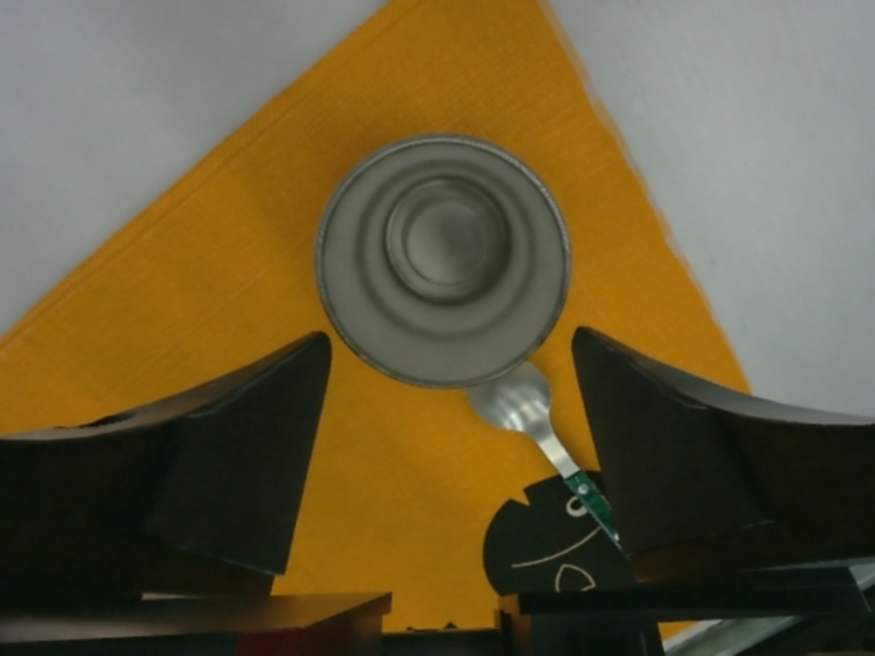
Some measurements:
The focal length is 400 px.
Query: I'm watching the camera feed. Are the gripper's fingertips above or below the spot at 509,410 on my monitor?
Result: The gripper's fingertips appear above the spot at 509,410 in the frame.
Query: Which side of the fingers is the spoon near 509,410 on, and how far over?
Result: Lining my fingers up with the spoon near 509,410 takes a sideways move of 2.9 cm right.
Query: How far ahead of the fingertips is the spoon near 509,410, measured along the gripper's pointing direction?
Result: The forward offset of the spoon near 509,410 from the gripper's fingertips along the gripper's axis is 0.9 cm.
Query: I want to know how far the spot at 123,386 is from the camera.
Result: The distance between the camera and the spot at 123,386 comes out to 21.4 cm.
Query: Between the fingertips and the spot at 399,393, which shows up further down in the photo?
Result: The spot at 399,393 is further down in the photo.
